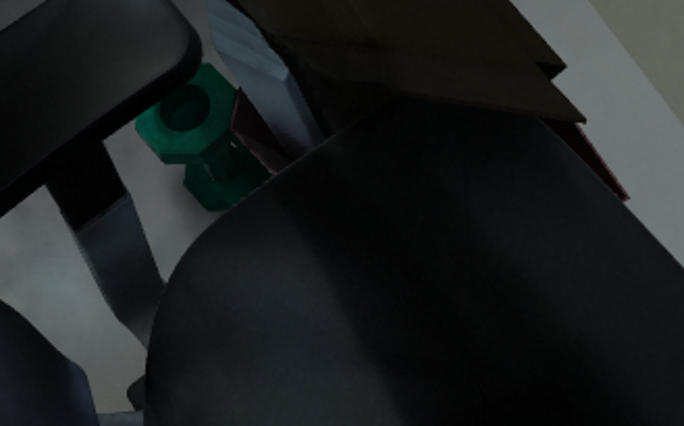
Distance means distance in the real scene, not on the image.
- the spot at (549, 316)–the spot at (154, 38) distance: 38.1 centimetres
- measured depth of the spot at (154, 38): 55.9 centimetres
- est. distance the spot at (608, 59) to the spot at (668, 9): 11.7 centimetres
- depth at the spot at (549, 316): 74.6 centimetres
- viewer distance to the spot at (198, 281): 78.0 centimetres
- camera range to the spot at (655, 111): 129.0 centimetres
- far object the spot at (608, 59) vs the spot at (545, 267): The spot at (608, 59)
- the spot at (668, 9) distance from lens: 133.7 centimetres
